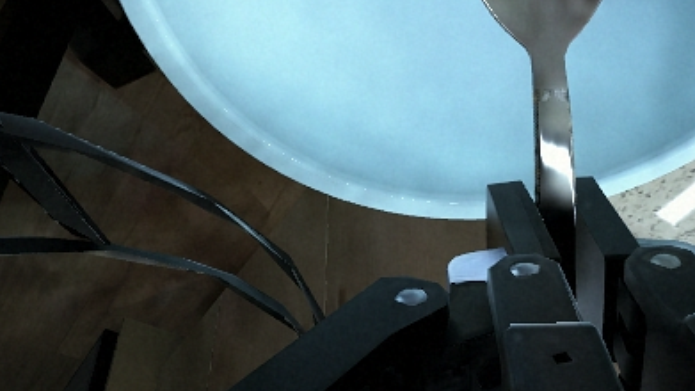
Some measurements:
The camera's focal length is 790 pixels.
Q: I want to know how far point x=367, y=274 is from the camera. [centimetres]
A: 102.1 cm
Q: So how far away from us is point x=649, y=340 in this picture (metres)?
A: 0.113 m
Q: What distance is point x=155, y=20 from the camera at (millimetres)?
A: 193 mm
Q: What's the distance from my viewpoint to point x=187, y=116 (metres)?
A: 1.400 m
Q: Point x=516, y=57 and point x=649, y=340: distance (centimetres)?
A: 15.7 cm
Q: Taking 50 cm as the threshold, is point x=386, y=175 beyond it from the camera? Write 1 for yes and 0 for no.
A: 0
